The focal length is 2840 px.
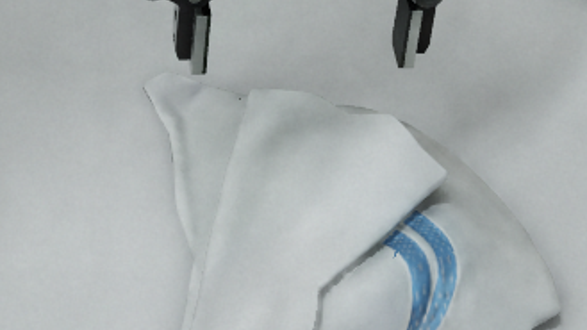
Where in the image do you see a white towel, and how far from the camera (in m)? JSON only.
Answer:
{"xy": [366, 266], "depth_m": 1.187}

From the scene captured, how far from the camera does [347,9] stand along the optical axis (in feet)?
4.580

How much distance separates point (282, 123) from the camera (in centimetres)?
127.2

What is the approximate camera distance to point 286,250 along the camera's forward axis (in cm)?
121.1

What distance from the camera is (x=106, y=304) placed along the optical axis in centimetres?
124.5

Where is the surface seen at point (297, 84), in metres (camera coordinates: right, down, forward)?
(0.002, -0.038, 1.354)

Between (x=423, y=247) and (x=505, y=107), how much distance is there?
0.179 m

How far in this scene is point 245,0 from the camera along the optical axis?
54.92 inches

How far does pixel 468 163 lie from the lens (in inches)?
52.16

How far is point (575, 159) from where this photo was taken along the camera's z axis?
4.370ft

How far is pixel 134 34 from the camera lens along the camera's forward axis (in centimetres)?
137.1

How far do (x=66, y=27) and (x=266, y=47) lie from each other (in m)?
0.096

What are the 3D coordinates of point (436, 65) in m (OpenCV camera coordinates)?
(0.069, -0.048, 1.372)

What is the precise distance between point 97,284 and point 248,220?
7.3 cm
